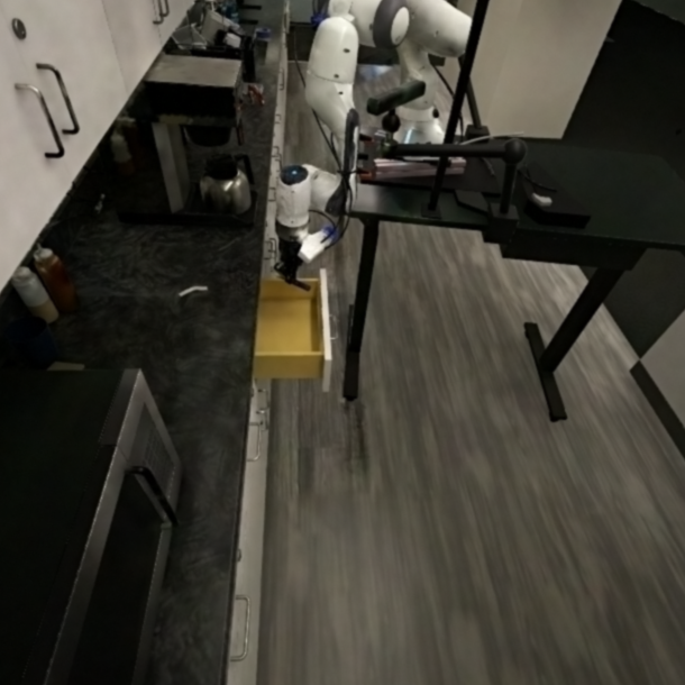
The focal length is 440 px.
The estimated depth of the spot at (455,475) from the camera is 191 cm.
In this photo, of the cabinet door @ (135,29) and the coffeemaker @ (152,152), the one closer to the camera is the cabinet door.
The vector from the cabinet door @ (135,29) to the spot at (563,572) has a length of 222 cm.
The depth of the spot at (549,244) is 144 cm.
The z-distance from the camera to the spot at (563,572) is 168 cm.
Looking through the camera, the spot at (137,301) is about 125 cm away.
Looking at the spot at (217,374) and the spot at (316,291), the one further back is the spot at (316,291).
The spot at (161,390) has a depth from the camera of 106 cm.
